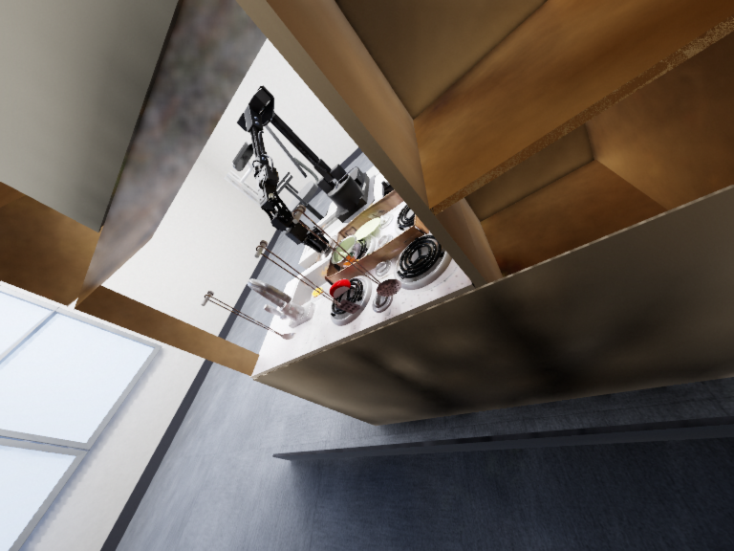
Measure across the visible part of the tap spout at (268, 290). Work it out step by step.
Real span ≈ 9.9 cm
Edges: (250, 279), (287, 303)
Span in pixels = √((287 − 250)² + (303 − 279)²) = 44 px
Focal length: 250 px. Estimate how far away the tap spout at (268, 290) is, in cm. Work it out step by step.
Distance = focal length × real span ÷ span in pixels = 250 × 9.9 ÷ 44 = 56.2 cm
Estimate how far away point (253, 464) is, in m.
1.390
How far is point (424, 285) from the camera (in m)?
0.431
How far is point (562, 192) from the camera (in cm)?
56.2
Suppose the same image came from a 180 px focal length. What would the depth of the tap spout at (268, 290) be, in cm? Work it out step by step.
Distance = focal length × real span ÷ span in pixels = 180 × 9.9 ÷ 44 = 40.5 cm
